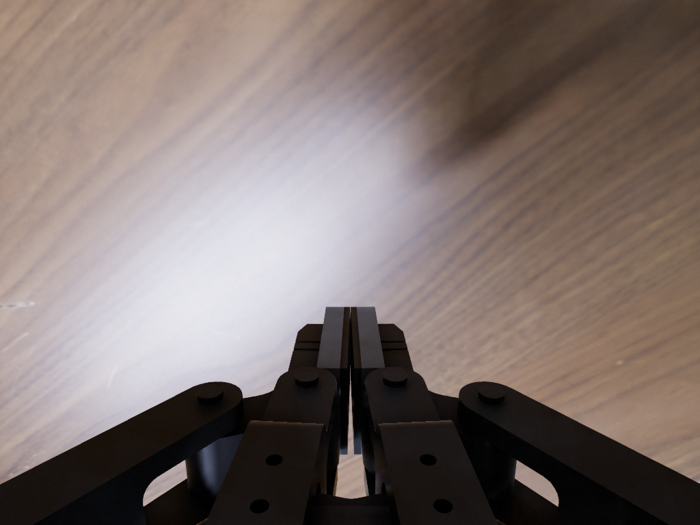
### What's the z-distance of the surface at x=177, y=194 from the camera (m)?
around 0.220m

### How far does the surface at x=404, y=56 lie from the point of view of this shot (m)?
around 0.195m

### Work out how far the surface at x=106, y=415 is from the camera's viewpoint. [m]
around 0.267m

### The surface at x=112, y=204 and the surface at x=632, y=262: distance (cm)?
around 21.6cm

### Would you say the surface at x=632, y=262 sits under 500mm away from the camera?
yep

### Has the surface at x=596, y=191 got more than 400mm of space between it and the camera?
nope

